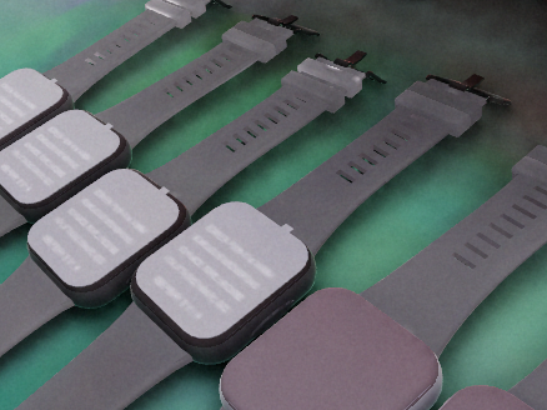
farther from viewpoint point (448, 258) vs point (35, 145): Point (35, 145).
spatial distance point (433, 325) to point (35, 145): 14.3 cm.
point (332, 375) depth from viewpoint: 18.8 cm.
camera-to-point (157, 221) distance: 22.8 cm.
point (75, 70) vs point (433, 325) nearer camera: Point (433, 325).
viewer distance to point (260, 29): 29.5 cm.
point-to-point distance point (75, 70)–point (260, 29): 7.5 cm.
